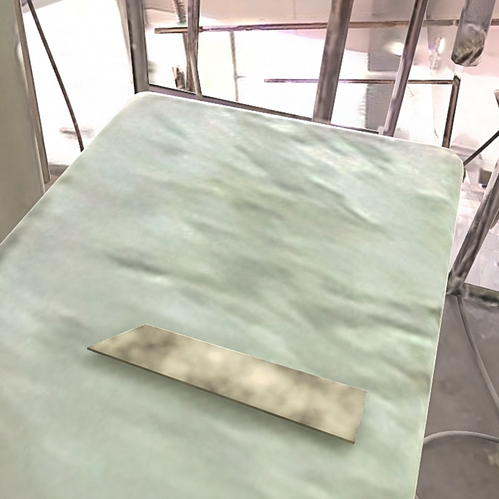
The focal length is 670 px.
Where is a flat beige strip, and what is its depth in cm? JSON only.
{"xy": [287, 398], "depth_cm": 14.0}
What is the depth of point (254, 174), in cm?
19.7
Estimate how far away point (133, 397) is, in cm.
14.0
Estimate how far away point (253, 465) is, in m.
0.13
